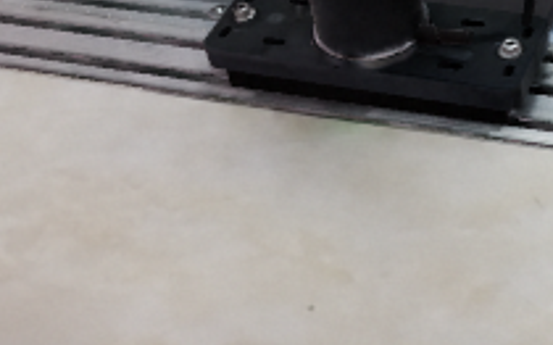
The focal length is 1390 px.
Give the 3D distance separating the surface at column 180, row 212 and the surface at column 146, row 235. Reply in plain English.
Answer: Close to 23 mm.
The surface at column 233, row 264 — depth? Reply in plain English.
Answer: Depth: 735 mm.
For this image, determine the depth of the surface at column 146, row 235. Reply in plain English.
Answer: About 765 mm from the camera.
